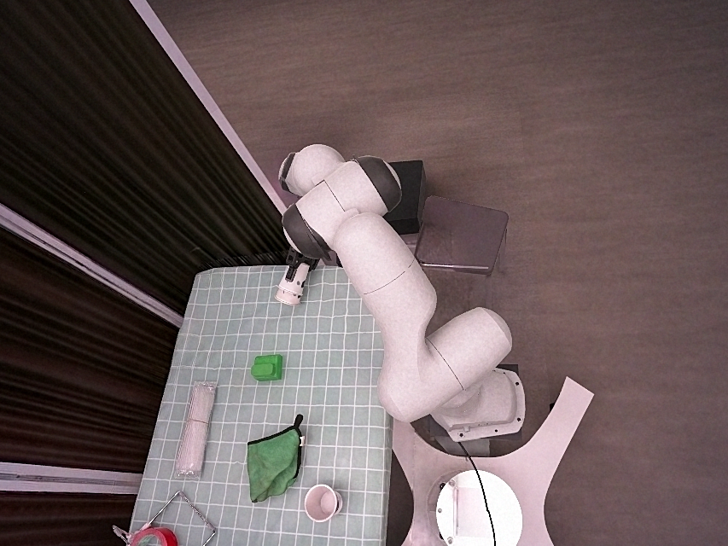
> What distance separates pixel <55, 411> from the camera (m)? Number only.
1.2
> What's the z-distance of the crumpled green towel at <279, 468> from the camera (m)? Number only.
1.1
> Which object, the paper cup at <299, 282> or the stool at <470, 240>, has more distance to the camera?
stool
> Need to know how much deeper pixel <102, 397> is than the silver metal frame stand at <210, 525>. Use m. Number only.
0.2
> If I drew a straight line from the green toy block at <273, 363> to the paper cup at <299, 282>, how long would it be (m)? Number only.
0.2
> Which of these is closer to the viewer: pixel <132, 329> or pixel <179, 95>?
pixel <179, 95>
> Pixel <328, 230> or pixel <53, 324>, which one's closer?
pixel <328, 230>
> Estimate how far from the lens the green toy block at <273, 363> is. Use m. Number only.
1.3
